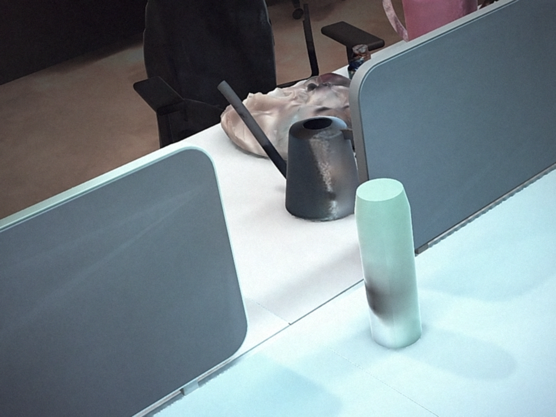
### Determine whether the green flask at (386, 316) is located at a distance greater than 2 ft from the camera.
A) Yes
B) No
A

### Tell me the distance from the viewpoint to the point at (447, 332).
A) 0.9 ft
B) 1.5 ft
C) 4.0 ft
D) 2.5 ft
C

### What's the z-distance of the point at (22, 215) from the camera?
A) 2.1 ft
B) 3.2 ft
B

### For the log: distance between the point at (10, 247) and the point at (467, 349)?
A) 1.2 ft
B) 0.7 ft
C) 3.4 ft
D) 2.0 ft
D

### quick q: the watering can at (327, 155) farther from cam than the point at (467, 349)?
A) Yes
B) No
A

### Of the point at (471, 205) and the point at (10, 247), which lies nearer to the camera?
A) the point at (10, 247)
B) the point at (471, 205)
A

